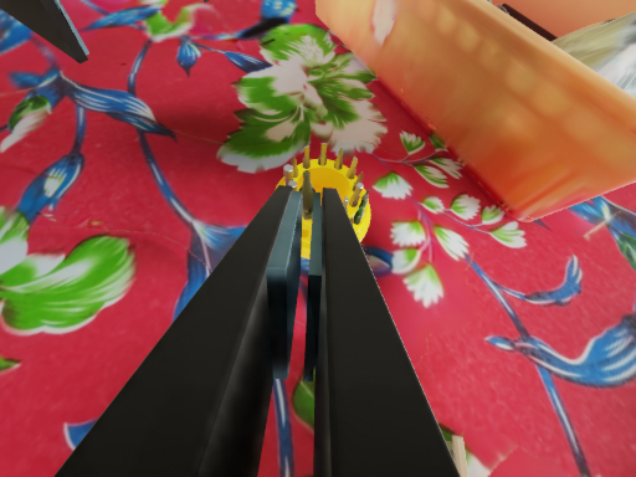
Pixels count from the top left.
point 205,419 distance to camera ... 1.7 cm
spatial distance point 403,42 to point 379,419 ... 19.9 cm
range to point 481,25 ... 10.2 cm
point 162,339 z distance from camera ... 2.3 cm
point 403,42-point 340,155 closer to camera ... Point 340,155
